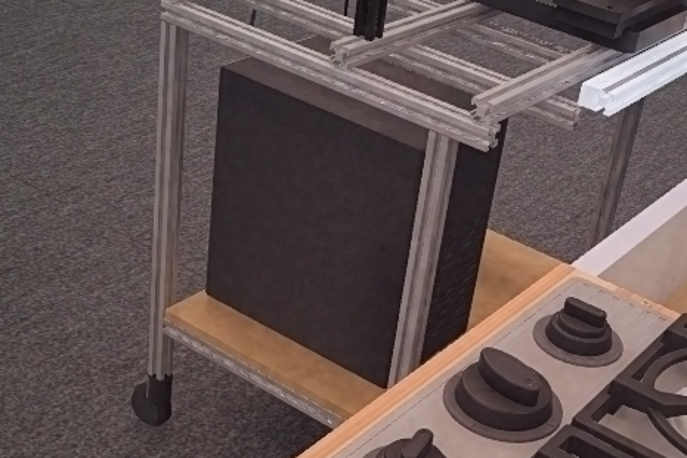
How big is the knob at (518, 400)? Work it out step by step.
True size: about 4.7 cm
Edges: (462, 372), (550, 416)
Size in pixels = sqrt((550 - 462)^2 + (416 - 372)^2) = 98 px
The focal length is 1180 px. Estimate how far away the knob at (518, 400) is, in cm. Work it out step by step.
Depth = focal length * true size / size in pixels = 1180 * 4.7 / 98 = 56.6 cm
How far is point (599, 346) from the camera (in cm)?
61.1
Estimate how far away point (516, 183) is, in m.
2.049
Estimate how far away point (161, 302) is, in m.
1.253
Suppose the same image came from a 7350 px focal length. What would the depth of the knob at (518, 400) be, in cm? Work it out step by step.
Depth = focal length * true size / size in pixels = 7350 * 4.7 / 98 = 352.5 cm
